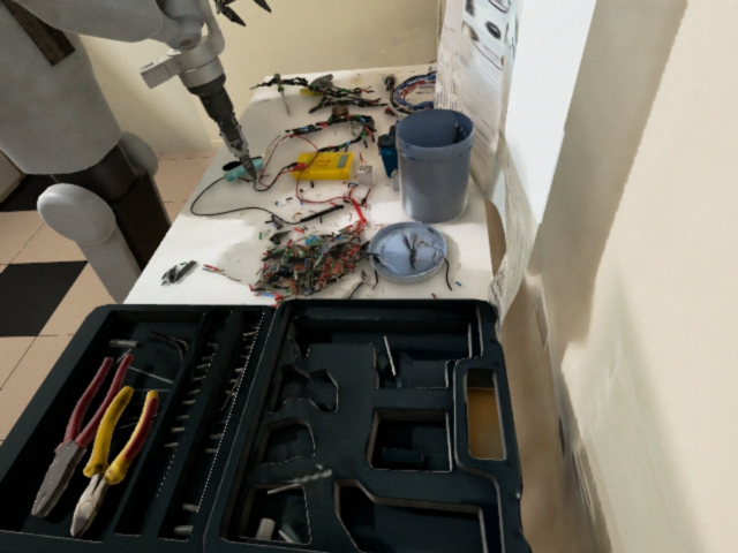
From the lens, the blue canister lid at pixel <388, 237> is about 76.9 centimetres away.
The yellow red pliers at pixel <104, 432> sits 53.2 centimetres from the camera.
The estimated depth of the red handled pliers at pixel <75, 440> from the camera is 53.7 centimetres.
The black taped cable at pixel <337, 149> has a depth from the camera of 96.2 centimetres.
